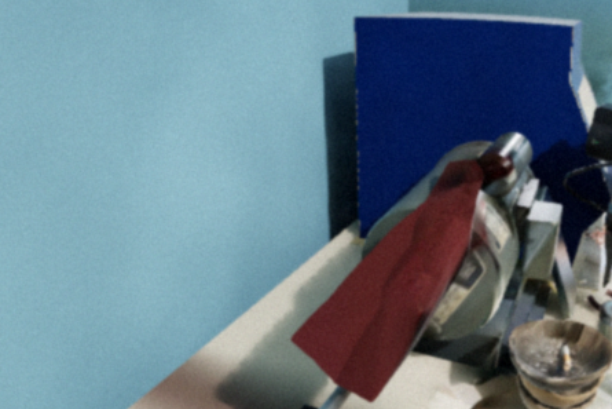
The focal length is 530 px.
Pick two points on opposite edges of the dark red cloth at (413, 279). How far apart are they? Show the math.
Real span ≈ 7.7 cm
Edge pixels: (375, 245), (439, 303)
Span in the image = √((439 − 375)² + (303 − 245)²) = 86 px
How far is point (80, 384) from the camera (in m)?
0.522
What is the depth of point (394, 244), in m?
0.468
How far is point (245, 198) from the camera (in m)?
0.764
